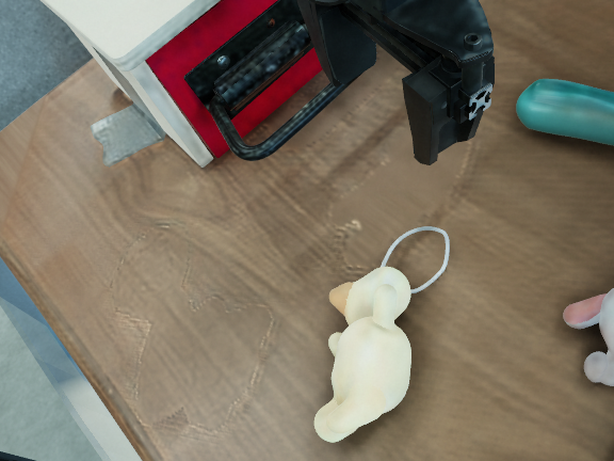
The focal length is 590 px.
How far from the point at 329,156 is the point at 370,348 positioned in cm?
14.3

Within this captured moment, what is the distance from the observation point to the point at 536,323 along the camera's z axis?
271mm

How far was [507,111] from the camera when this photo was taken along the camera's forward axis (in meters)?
0.337

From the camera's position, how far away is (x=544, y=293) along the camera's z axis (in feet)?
0.910

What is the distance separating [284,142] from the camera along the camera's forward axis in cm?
32.2

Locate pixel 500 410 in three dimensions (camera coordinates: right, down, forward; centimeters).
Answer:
(8.6, 7.9, 25.7)

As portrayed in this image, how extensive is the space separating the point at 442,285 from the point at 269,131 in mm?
158

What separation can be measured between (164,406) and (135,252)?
10.2 cm

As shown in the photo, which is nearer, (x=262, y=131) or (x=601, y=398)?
(x=601, y=398)

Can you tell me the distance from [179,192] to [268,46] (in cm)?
10.7

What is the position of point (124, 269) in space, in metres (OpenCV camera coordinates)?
(-0.110, 0.024, 0.362)

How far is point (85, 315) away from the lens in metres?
0.353

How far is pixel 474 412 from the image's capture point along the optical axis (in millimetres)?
260

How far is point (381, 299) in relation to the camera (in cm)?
26.3

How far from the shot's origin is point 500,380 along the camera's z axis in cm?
26.4

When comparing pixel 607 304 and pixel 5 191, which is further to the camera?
pixel 5 191

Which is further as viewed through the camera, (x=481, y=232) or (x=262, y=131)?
(x=262, y=131)
